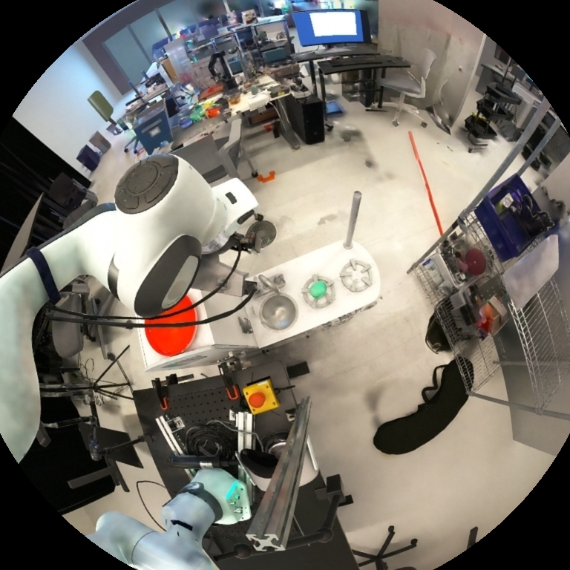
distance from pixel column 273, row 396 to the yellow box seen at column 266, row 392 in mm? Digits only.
20
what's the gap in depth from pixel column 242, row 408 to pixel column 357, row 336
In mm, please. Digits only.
680
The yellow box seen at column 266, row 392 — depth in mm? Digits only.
511
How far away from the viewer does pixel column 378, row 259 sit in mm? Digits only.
1329
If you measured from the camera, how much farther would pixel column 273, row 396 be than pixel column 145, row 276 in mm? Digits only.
320
